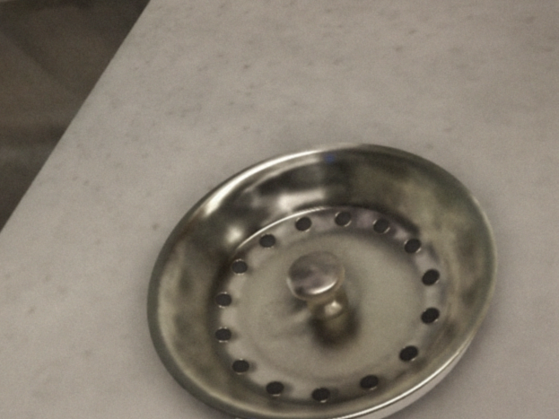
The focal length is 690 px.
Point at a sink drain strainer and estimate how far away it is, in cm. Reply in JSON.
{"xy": [250, 306], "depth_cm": 18.0}
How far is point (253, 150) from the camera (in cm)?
23.6
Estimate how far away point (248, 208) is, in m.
0.194
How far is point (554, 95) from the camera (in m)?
0.207
